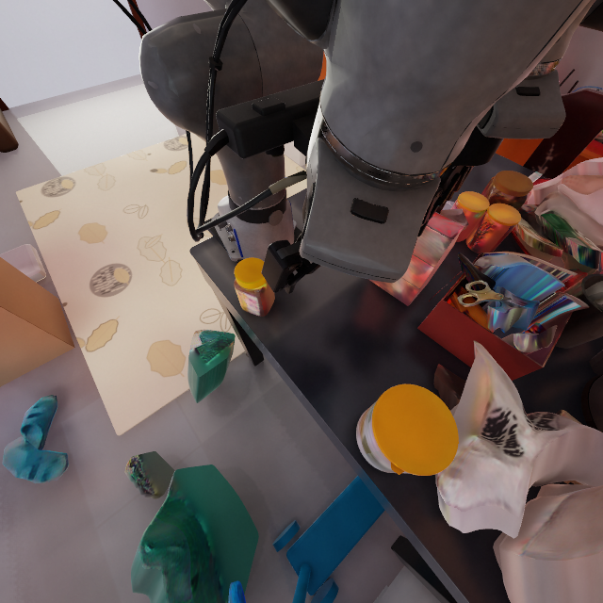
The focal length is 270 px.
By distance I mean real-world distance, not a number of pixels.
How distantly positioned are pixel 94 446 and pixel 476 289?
142.8 cm

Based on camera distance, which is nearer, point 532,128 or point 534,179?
point 532,128

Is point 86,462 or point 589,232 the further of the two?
point 86,462

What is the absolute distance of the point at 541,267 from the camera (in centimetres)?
44.6

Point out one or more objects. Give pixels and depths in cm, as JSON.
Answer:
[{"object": "white printed plastic bag", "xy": [499, 476], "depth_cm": 32.7}]

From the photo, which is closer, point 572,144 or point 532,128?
point 532,128

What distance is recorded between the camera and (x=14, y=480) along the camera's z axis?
1037mm

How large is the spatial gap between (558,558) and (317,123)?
18.18 inches

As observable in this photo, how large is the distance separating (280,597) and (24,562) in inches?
34.08

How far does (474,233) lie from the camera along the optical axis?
0.635 meters

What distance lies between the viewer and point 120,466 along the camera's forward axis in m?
1.063

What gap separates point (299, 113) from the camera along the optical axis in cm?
20.5

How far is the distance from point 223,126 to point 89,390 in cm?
144.3

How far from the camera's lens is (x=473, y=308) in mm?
475

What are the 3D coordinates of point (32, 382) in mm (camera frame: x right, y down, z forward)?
(-1210, 362, 1230)

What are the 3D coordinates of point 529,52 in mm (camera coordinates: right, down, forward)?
(80, -87, 96)

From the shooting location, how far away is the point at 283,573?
0.909m

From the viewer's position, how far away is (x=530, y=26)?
88 millimetres
